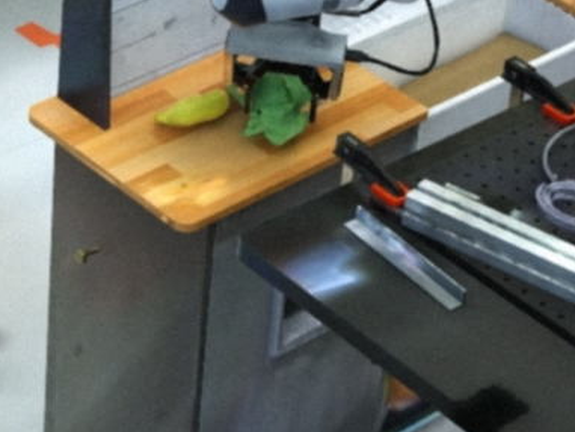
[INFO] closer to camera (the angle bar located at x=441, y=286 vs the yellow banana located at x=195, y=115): angle bar
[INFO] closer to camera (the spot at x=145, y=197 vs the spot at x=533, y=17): spot at x=145, y=197
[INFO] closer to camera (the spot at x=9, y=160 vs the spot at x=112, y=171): spot at x=112, y=171
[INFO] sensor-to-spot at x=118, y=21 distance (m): 3.16
